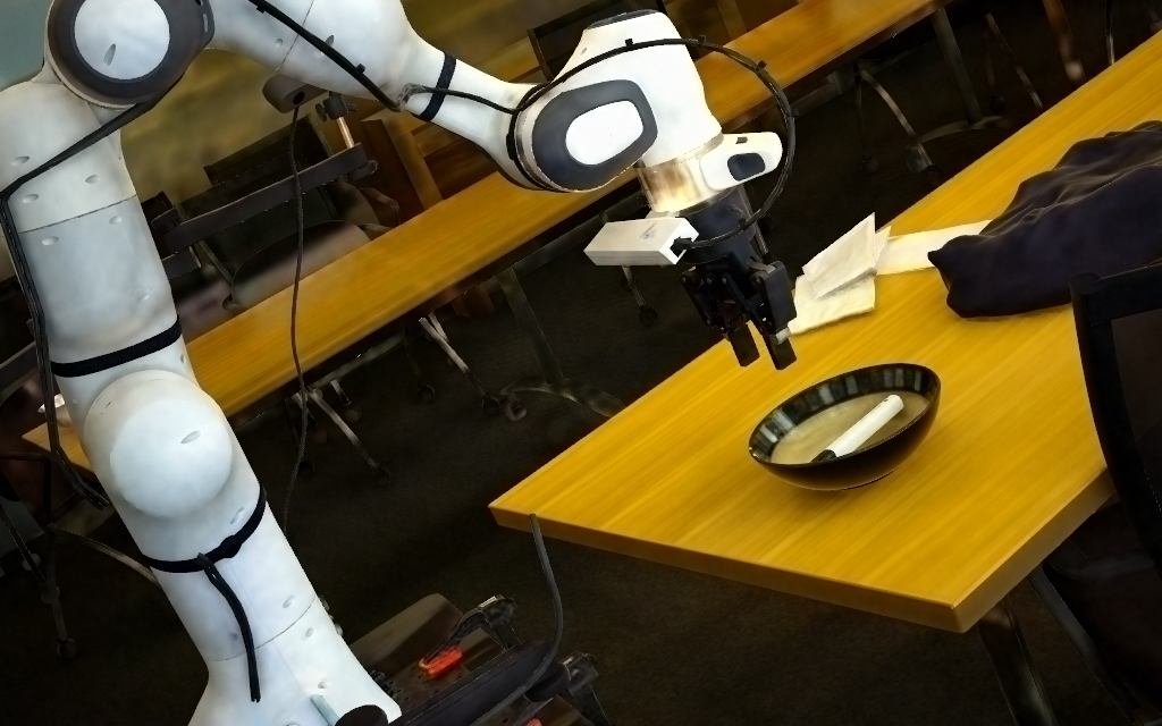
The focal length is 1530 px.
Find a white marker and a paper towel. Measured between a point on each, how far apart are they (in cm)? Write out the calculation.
White marker: pixel (867, 425), depth ≈ 153.8 cm
Paper towel: pixel (856, 256), depth ≈ 204.4 cm
Difference in the image plane ≈ 22.0 cm
Depth difference = 204.4 - 153.8 = 50.6 cm
Straight-line distance = √(difference in the image plane² + depth difference²) = √(22.0² + 50.6²) = 55.2 cm
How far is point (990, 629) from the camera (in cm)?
180.5
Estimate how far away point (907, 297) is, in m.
1.931
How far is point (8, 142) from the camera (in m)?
1.178
